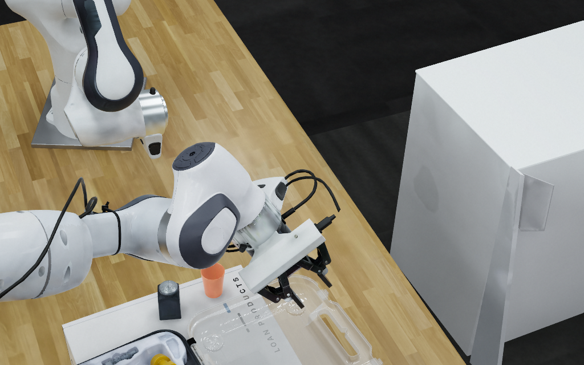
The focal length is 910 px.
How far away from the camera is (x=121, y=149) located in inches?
78.05

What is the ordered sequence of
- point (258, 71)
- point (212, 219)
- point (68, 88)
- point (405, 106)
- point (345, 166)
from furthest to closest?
point (405, 106), point (345, 166), point (258, 71), point (68, 88), point (212, 219)

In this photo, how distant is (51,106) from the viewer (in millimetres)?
2076

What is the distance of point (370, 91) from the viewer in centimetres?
339.6

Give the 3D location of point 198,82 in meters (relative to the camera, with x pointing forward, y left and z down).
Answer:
(2.177, 0.226, -0.239)

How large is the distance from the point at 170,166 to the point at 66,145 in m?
0.237

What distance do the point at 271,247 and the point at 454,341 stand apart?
1.344 m

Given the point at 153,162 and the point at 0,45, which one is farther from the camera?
the point at 0,45

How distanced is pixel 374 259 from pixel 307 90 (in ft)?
5.574

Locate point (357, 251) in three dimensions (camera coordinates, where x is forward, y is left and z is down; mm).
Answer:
(1783, -130, 136)

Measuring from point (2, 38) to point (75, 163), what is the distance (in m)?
0.540

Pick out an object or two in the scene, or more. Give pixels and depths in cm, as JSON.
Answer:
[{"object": "orange cup", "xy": [213, 288], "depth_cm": 151.5}]

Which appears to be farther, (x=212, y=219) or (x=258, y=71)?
(x=258, y=71)

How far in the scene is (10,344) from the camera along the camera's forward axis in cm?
159.7

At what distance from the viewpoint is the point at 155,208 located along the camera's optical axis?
4.307ft

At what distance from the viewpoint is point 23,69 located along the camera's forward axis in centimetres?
219.9

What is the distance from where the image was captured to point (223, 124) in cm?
206.5

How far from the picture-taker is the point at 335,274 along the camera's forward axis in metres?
1.738
